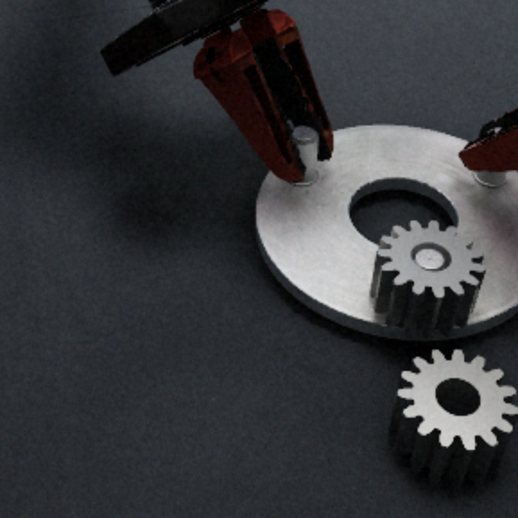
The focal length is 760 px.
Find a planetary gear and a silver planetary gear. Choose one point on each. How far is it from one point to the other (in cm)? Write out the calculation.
Planetary gear: pixel (397, 285), depth ≈ 28.4 cm
Silver planetary gear: pixel (466, 411), depth ≈ 27.6 cm
Offset across the image ≈ 5.1 cm
Depth offset = 28.4 − 27.6 = 0.8 cm
Total distance = √(offset across the image² + depth offset²) = √(5.1² + 0.8²) = 5.2 cm
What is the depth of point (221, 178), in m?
0.387
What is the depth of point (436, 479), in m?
0.263
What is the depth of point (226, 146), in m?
0.407
